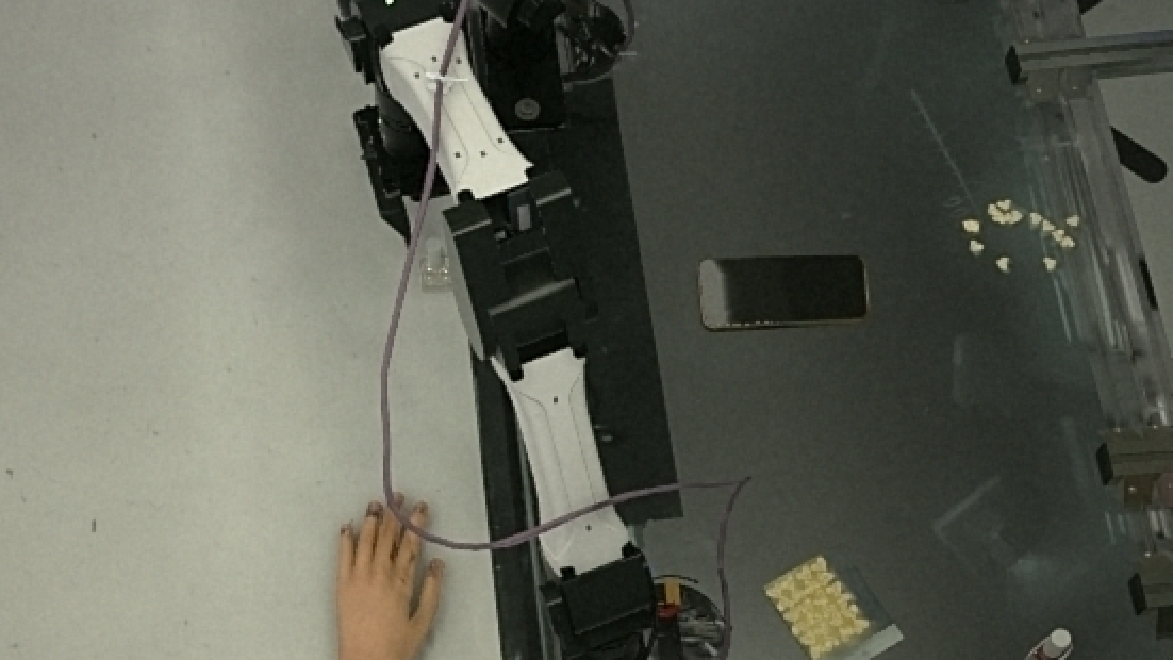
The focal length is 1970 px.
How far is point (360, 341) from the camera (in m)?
1.79
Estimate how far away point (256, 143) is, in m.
1.87
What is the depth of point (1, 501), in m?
1.74
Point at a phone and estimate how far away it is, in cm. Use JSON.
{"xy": [805, 279], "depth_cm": 179.3}
